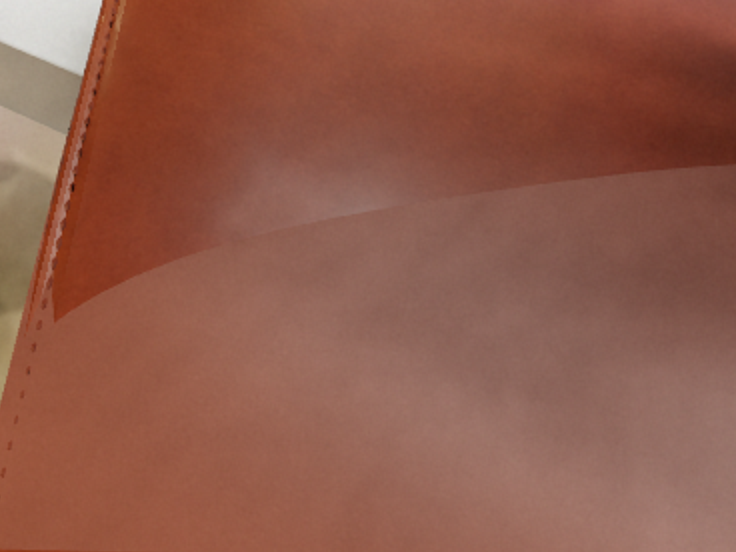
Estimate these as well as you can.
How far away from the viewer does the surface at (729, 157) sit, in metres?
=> Depth: 0.150 metres.
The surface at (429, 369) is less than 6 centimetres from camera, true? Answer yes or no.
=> No.
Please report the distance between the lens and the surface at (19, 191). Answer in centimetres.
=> The camera is 108.1 centimetres from the surface at (19, 191).
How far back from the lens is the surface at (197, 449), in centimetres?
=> The camera is 10.3 centimetres from the surface at (197, 449).
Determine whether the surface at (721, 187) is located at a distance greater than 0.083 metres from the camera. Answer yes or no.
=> Yes.
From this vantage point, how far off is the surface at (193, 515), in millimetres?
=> That's 98 millimetres.
